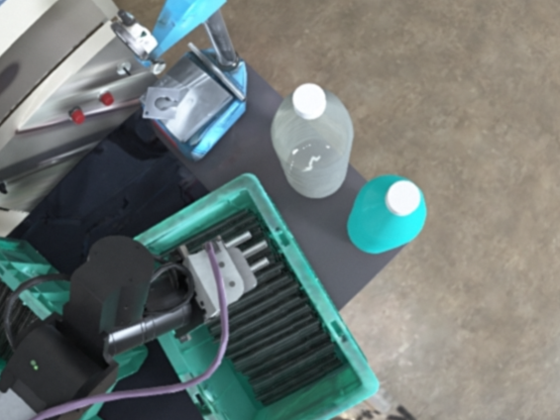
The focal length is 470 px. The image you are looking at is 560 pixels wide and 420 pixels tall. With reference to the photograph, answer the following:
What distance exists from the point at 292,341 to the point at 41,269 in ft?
1.422

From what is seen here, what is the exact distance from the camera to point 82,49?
0.578 meters

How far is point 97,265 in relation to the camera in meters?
0.357

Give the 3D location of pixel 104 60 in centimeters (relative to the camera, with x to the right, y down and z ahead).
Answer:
(-25.0, -20.4, 60.1)

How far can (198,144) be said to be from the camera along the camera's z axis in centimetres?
71.2

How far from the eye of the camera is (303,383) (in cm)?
65.5

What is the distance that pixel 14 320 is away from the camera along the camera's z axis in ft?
2.188

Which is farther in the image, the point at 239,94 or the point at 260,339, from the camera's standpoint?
the point at 239,94

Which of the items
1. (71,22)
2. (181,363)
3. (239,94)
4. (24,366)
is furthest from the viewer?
(239,94)

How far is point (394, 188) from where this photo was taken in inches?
16.21

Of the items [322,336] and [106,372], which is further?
[322,336]

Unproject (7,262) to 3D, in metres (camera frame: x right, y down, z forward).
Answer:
(-0.408, 0.087, 0.616)

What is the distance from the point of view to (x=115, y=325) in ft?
1.259

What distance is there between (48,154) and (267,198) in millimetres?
375

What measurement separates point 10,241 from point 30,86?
11.25 inches

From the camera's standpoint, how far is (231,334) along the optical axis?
62.0 centimetres

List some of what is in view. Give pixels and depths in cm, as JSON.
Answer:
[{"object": "clear plastic bottle", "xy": [314, 161], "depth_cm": 49.3}, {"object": "blue stand", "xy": [177, 17], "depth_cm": 50.5}, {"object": "silver slotted plate", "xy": [170, 93], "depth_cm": 68.9}]

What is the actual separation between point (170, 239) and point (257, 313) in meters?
0.152
